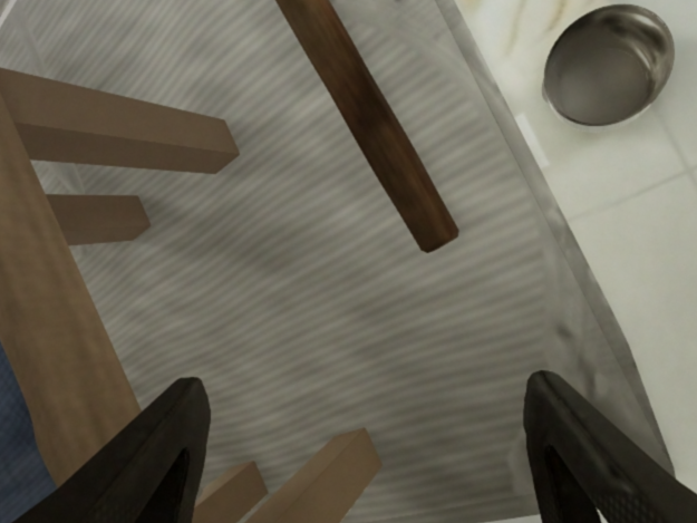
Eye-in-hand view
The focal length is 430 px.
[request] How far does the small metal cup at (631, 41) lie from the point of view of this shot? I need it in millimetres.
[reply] 269 millimeters.
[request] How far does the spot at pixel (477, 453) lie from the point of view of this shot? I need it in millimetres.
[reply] 356 millimeters.
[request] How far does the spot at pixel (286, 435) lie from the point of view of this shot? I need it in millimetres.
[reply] 453 millimeters.
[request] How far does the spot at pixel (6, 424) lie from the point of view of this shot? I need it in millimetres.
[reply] 179 millimeters.
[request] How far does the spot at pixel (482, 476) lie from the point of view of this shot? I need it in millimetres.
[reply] 357 millimeters.
